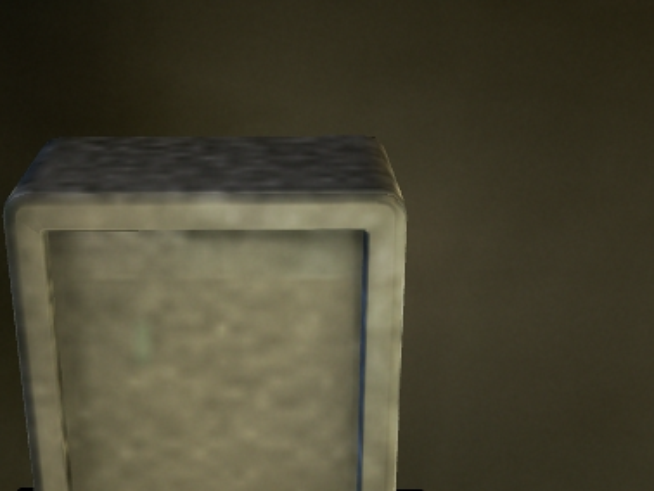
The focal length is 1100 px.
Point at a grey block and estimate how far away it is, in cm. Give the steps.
Position in the image: (251, 408)
Edge pixels: (20, 378), (399, 378)
Size in the image = 399 - 20 = 379 px
True size ≈ 4.9 cm
Depth = focal length × true size / size in the image = 1100 × 4.9 / 379 = 14.2 cm
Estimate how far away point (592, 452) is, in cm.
23.1
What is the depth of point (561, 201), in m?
0.209
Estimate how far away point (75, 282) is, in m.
0.140
